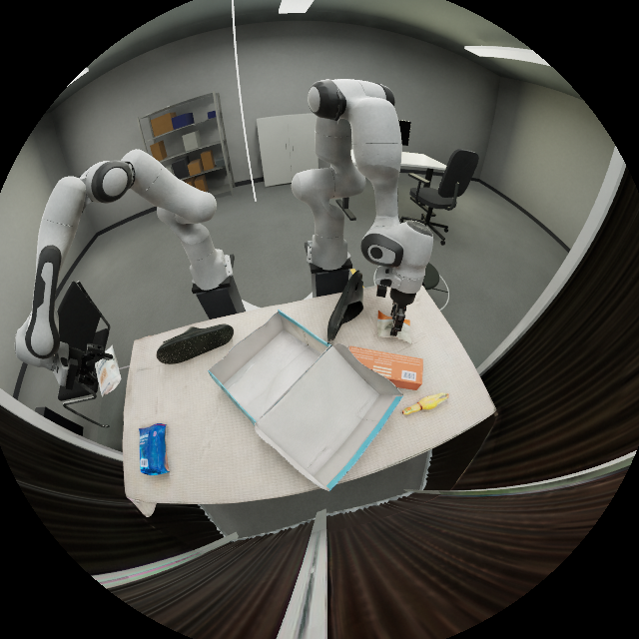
<question>How much distance lies between point (319, 99) and the blue snack bag at (152, 433), point to point?</question>
<answer>93.5 cm</answer>
<question>Estimate how far from the lens the yellow rubber chicken at (429, 404) is.</question>
<answer>56.6 cm</answer>
<question>What depth does the camera see the shoebox at (302, 369) at?</question>
<answer>66.7 cm</answer>
<question>For this image, determine the depth of the white snack bag at (110, 367).</question>
<answer>50.3 cm</answer>
<question>Tell me the distance from the viewpoint to point (368, 93).</question>
<answer>34.9 cm</answer>
<question>How far is the blue snack bag at (152, 433) from me, looking through this camera?</question>
<answer>49.7 cm</answer>
<question>Point (415, 387) — depth?</question>
<answer>60.5 cm</answer>
